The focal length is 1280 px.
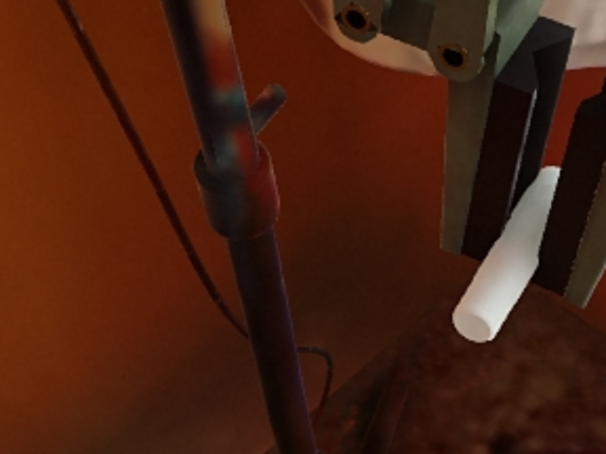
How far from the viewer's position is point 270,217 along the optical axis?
1.385ft

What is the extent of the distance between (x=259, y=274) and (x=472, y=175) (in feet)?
0.650

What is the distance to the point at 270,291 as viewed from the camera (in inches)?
17.84

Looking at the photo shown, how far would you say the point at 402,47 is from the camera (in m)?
0.517

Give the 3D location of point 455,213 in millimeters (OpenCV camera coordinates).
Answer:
(31, -3, 263)

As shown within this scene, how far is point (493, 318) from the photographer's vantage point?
0.814ft

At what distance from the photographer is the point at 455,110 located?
244 mm

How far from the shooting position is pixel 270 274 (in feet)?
1.465

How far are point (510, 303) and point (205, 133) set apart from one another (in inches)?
6.35

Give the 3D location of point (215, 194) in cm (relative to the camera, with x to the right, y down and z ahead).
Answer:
(-2.8, -1.0, 40.8)

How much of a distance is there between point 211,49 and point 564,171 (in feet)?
0.485

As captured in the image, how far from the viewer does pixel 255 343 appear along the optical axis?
0.480 metres

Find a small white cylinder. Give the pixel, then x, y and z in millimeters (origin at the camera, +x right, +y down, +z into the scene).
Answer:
(524, 236), at (45, 2, 260)

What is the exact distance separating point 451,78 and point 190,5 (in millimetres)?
134

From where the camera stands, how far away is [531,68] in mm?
237
